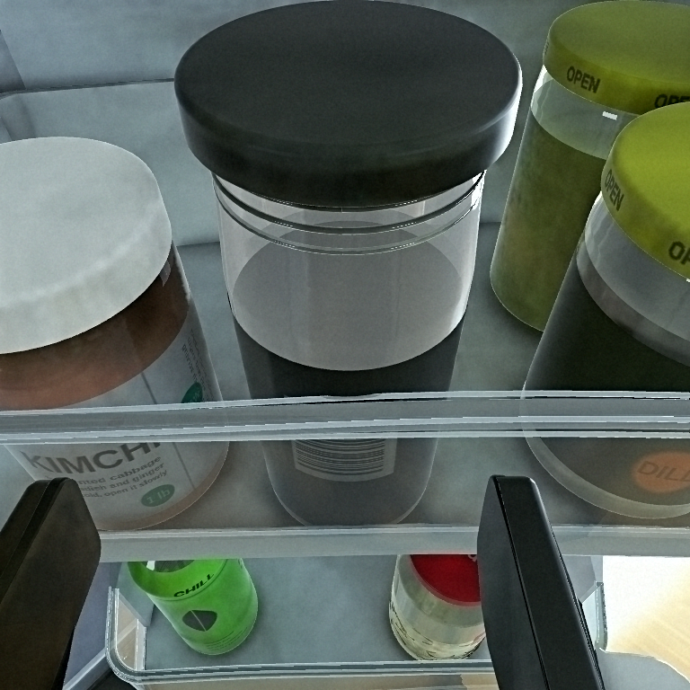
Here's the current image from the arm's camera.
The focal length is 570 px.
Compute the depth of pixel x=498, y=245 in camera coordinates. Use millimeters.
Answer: Approximately 285 mm.
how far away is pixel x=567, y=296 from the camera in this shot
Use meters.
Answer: Approximately 0.189 m.
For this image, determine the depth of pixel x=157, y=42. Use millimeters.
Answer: Approximately 256 mm.
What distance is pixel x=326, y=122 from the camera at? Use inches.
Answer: Approximately 3.8 in.
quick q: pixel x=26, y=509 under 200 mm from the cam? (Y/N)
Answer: Y.
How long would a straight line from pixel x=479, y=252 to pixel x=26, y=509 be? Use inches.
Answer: Approximately 11.3 in.
